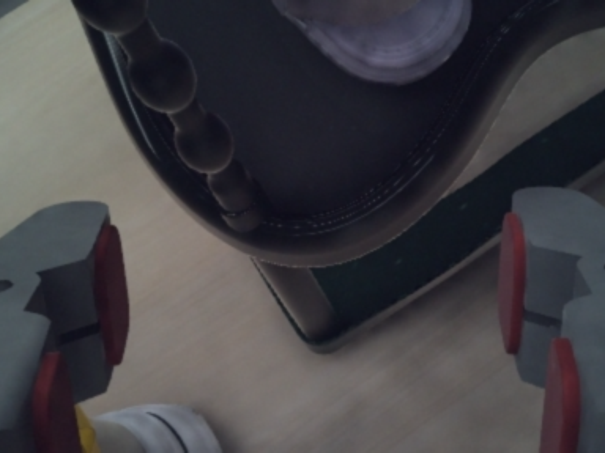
> How far is pixel <145, 438> to pixel <18, 431>? Report lengths in cm. Number only.
18.3
> Can you tell how far pixel <145, 438> is from the camera? Report lengths in cm. Number only.
27.3
> Tell me how far into the scene pixel <407, 436> sits, measured from the camera. Report lengths in cm. Number only.
29.3
> Would you say pixel <411, 304> or pixel <210, 90> is farther from the camera?
pixel <411, 304>
> checking depth order, pixel <397, 395> or pixel <18, 431> nearer the camera?
pixel <18, 431>
